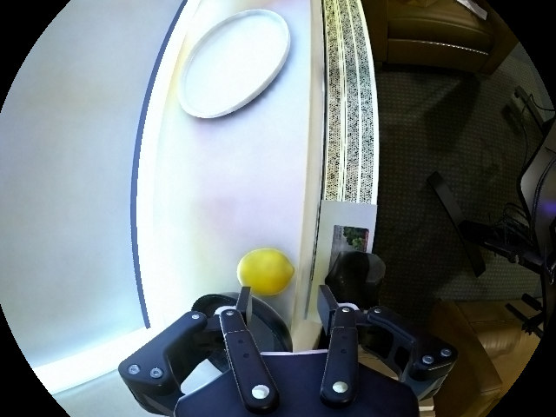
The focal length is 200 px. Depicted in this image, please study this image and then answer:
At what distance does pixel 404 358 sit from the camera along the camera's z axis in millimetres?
70

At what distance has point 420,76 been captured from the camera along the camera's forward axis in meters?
0.76

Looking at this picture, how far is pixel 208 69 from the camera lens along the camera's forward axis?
0.33 meters

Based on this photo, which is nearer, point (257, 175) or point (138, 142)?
point (257, 175)

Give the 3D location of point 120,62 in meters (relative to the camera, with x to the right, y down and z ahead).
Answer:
(-0.353, -0.326, 0.270)

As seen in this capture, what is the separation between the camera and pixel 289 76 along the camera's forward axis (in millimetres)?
271

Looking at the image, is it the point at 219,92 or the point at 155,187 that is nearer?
the point at 219,92

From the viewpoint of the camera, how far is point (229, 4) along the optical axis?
1.048 feet

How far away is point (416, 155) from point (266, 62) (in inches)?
35.43

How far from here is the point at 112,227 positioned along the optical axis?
1.117 feet

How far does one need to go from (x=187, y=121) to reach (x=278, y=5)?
12.59 inches

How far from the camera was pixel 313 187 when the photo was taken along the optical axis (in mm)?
388

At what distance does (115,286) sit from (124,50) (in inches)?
21.64

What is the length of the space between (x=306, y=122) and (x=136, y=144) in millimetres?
379

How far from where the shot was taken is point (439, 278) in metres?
0.79

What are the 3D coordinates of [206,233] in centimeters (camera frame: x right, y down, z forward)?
(-12.9, 4.5, 34.9)

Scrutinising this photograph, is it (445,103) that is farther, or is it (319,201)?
(445,103)
